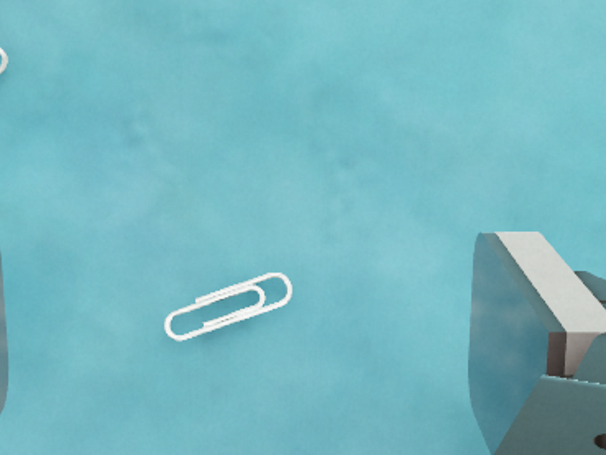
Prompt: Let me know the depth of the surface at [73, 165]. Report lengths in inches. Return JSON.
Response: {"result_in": 10.1}

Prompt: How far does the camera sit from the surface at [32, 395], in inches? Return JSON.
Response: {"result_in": 9.7}

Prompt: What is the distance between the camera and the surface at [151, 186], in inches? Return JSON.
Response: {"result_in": 10.0}

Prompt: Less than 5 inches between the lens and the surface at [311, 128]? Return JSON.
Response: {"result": false}

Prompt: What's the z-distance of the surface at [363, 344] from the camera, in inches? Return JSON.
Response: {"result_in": 9.7}

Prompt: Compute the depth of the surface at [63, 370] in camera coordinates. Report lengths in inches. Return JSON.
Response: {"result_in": 9.7}

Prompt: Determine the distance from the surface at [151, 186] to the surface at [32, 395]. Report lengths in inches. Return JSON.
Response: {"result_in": 2.0}

